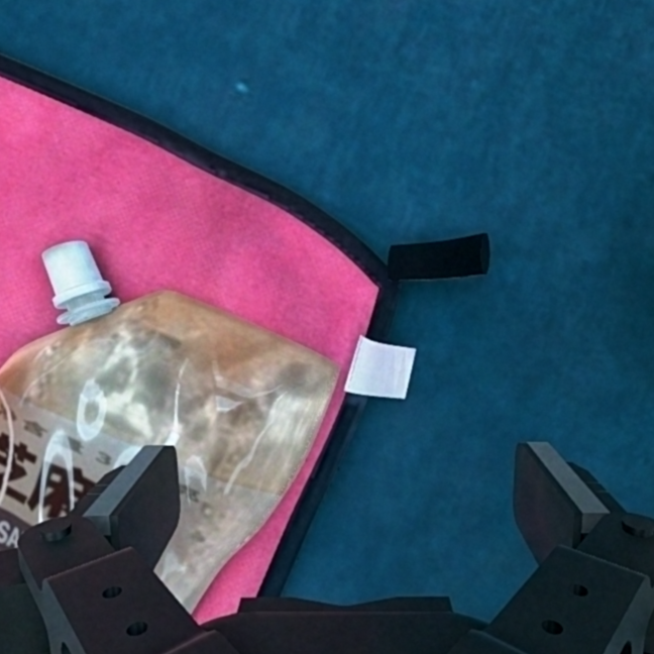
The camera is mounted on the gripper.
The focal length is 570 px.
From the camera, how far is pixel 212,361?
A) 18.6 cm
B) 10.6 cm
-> A
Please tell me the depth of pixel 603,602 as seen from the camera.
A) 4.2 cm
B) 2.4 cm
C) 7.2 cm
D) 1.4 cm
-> C
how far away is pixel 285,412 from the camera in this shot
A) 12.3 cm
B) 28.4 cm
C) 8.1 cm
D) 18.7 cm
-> D
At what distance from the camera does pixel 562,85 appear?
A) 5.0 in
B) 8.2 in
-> B
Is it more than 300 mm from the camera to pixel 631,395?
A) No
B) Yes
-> A
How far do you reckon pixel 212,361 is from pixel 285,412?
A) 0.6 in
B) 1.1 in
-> B
